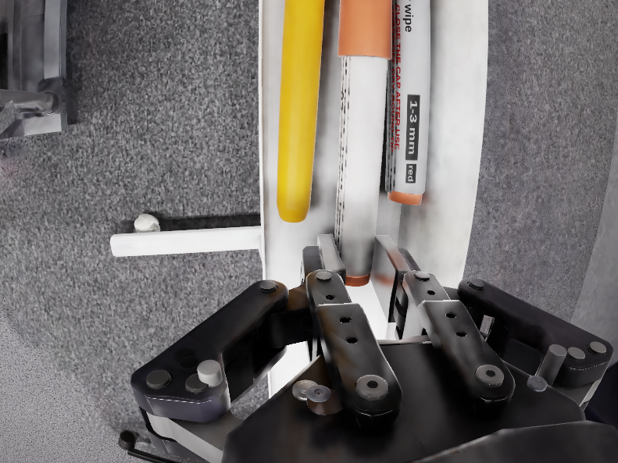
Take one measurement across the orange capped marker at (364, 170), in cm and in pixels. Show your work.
Actual size ~ 1.7 cm
Edge pixels: (337, 170), (380, 171)
Apparent size = sqrt((380 - 337)**2 + (171 - 170)**2) = 43 px
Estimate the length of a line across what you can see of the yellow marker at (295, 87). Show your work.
Actual size ~ 1.5 cm
Edge pixels: (279, 87), (318, 89)
Apparent size = sqrt((318 - 279)**2 + (89 - 87)**2) = 39 px
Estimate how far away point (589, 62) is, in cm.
103.2
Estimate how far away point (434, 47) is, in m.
0.14
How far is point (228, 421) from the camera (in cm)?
7.6
